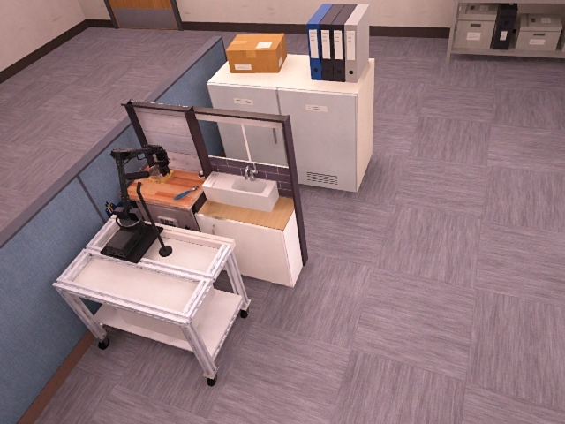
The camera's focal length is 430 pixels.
(1) Point column 410, row 276 vs point column 121, row 261: is the first one farther from the camera? True or false?
Solution: True.
(2) How much distance separates the camera from point column 357, row 121? Tell me briefly.
Solution: About 2.38 m from the camera.
(3) I want to know how far point column 357, row 121 is from point column 344, row 313. Tell me briefly.
Solution: About 1.03 m apart.
